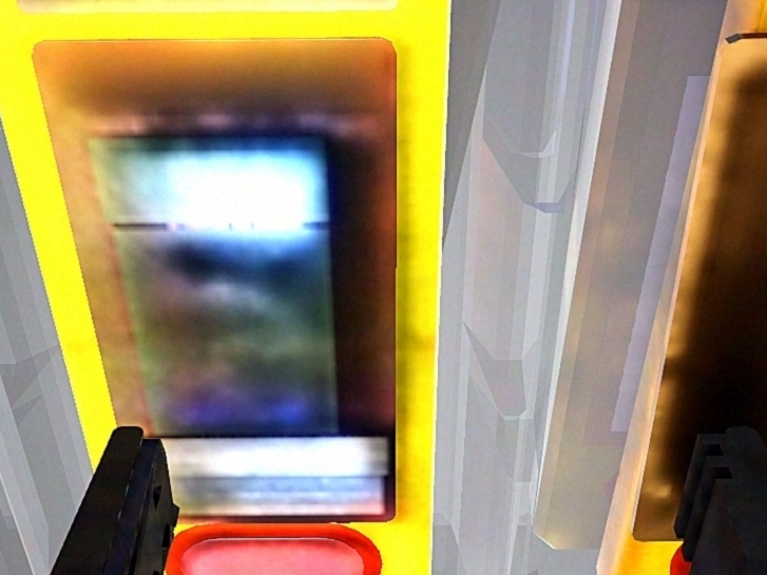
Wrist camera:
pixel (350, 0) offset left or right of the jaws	1 cm to the left
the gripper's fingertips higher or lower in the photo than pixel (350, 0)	lower
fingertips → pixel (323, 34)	6 cm
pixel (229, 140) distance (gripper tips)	5 cm
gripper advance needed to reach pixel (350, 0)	3 cm
